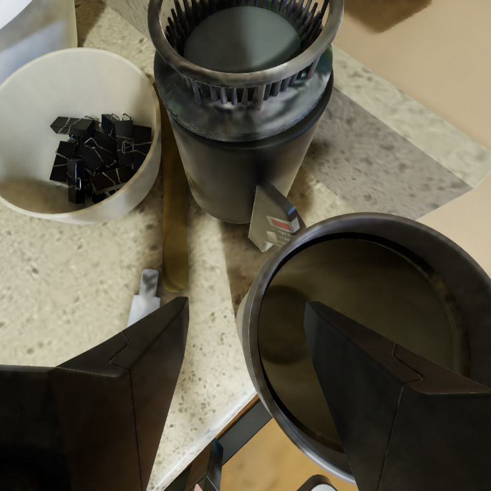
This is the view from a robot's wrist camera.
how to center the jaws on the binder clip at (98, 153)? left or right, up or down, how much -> 13.9cm to the left and 5.3cm up
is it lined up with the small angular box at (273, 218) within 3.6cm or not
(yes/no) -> yes
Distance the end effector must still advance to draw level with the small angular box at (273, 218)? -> ~10.1cm
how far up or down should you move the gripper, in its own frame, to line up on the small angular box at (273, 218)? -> 1.2cm up
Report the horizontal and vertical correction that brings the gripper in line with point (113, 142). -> 12.7cm to the left and 6.4cm up
